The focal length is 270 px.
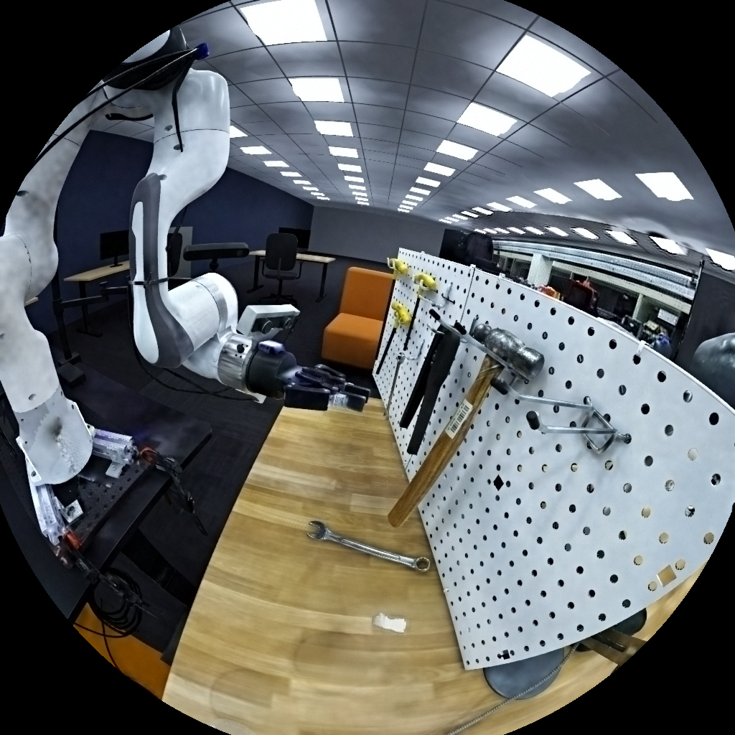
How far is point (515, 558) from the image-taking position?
0.20 metres

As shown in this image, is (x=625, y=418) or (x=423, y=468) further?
(x=423, y=468)

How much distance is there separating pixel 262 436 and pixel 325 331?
1042mm

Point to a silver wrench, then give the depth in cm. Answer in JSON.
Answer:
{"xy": [409, 562], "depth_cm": 34.0}

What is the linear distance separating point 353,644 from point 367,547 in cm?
16.2

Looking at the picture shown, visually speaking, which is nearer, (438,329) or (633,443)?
(633,443)

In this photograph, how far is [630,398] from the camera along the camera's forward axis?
0.413 ft

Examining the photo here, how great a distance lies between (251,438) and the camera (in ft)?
4.86

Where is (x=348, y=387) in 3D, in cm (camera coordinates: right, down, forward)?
(-2.8, 2.9, 39.8)

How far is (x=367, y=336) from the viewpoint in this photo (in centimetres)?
219.4

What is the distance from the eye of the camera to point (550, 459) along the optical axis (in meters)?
0.20

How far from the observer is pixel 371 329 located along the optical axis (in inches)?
92.17

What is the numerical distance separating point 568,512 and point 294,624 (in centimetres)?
34.6

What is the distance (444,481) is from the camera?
1.242ft

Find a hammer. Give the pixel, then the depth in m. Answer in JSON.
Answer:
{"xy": [459, 422], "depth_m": 0.278}

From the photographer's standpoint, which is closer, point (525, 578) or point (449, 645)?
point (525, 578)

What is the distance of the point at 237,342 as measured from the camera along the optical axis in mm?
378

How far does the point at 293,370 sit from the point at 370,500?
270 millimetres

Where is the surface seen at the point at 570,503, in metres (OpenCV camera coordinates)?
(0.170, 0.114, 0.160)
